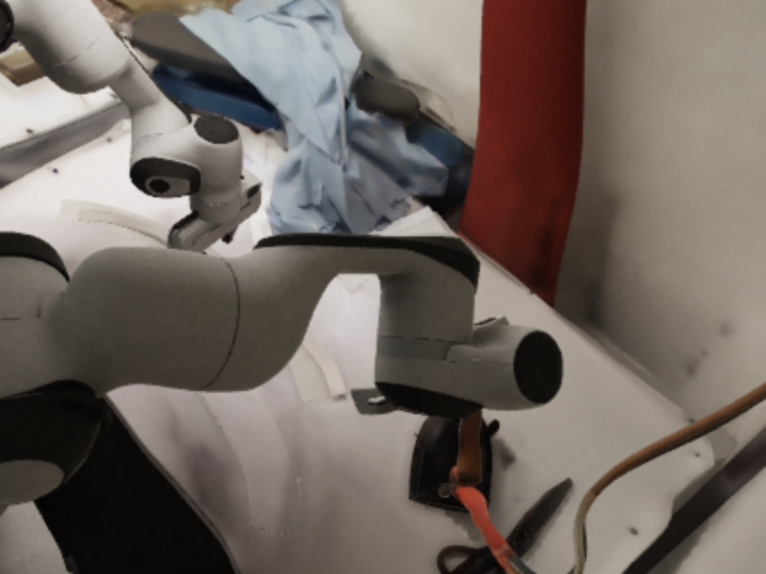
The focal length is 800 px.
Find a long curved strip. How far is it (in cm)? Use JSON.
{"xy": [66, 208], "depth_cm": 158.8}
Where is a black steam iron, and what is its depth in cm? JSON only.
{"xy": [441, 443], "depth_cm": 130.8}
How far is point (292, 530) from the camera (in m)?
1.220
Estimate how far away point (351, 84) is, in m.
1.604
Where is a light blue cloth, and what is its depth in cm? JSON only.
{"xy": [313, 84], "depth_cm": 159.2}
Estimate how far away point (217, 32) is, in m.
1.731
